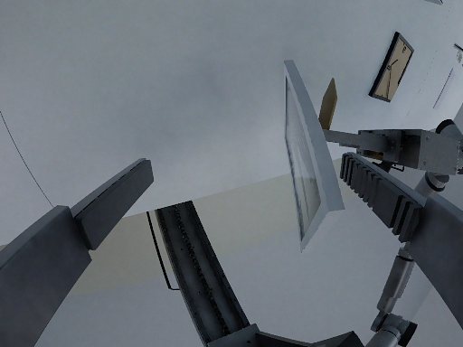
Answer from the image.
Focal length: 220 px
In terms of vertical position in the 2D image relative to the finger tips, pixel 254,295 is further down.
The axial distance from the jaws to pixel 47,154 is 12 centimeters.
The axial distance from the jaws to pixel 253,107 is 28 centimeters.
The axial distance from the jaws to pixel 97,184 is 18 centimeters.
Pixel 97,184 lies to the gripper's left.
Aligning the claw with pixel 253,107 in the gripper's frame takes 2 centimeters right and 1 centimeter up.
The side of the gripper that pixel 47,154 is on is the left.
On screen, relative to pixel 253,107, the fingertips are lower.
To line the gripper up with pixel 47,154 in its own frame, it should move 28 centimeters left and 3 centimeters down.
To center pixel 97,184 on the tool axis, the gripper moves 24 centimeters left and 10 centimeters down.
